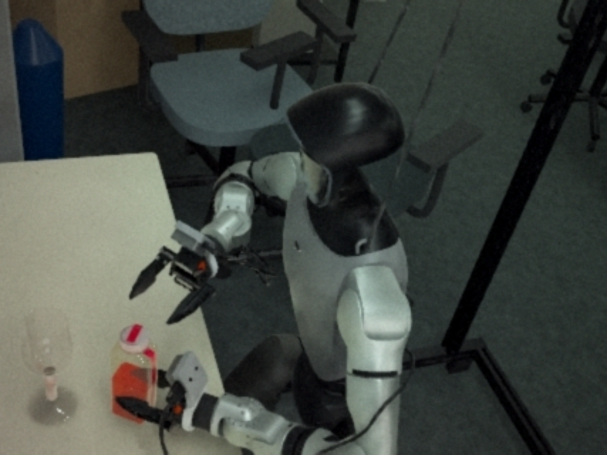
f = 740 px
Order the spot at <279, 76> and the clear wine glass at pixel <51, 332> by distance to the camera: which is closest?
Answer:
clear wine glass at pixel <51, 332>
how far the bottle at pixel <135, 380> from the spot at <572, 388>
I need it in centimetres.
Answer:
165.3
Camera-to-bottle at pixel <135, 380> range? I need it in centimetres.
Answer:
100.2
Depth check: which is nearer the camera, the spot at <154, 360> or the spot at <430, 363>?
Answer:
spot at <154, 360>
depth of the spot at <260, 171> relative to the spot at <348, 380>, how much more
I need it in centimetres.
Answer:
26.6
